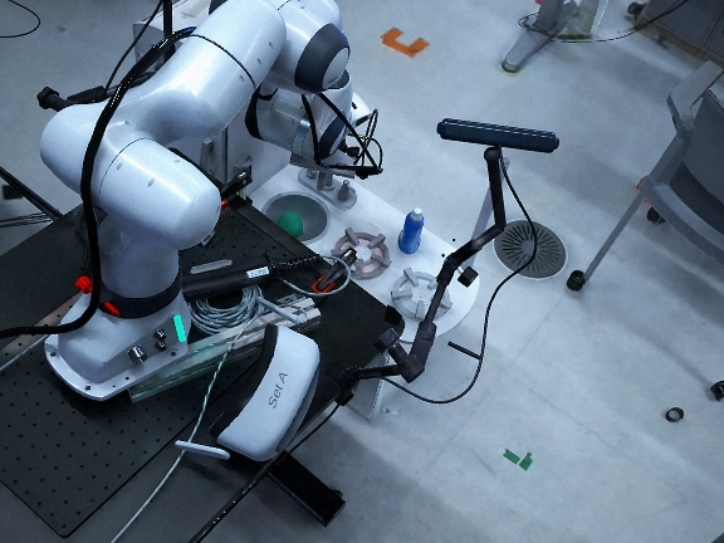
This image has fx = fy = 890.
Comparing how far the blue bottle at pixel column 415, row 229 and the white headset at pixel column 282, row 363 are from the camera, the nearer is the white headset.
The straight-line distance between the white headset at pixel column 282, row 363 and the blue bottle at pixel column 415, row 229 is 0.74 m.
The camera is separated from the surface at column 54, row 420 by 1.35 m.
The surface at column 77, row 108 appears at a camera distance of 1.14 m.
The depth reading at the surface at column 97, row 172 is 1.10 m.
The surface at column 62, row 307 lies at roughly 1.47 m from the camera.
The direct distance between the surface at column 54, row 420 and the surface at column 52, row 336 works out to 0.13 m.
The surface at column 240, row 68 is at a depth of 1.15 m.
